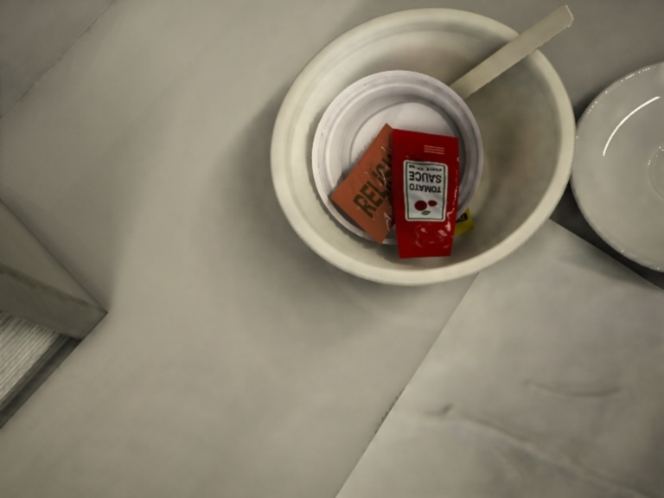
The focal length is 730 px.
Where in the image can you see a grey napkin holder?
[28, 280]

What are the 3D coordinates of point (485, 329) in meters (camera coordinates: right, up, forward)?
(0.081, -0.043, 0.388)

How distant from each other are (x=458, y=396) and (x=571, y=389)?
2.22 inches

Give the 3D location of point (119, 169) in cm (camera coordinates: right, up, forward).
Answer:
(-13.6, 5.1, 46.8)

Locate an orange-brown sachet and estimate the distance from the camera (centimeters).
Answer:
(360,198), 39.5 centimeters

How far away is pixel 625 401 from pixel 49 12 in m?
0.418

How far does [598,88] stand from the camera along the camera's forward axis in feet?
1.367

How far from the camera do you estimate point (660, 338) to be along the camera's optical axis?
366 millimetres

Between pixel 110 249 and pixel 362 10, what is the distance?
21.9 cm

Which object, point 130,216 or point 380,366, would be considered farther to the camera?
point 130,216

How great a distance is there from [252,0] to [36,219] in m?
0.201

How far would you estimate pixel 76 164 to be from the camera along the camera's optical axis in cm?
47.6

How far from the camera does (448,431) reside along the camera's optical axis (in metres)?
0.375

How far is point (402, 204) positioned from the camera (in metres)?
0.388

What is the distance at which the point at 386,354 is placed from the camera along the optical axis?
0.396 metres

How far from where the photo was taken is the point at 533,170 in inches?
15.21

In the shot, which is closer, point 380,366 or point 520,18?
point 380,366

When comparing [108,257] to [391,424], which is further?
[108,257]

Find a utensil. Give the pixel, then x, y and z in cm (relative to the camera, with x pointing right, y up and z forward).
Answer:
(486, 72), at (8.1, 9.3, 38.3)

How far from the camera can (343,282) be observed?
413 millimetres

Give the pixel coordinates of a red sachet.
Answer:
[429,204]
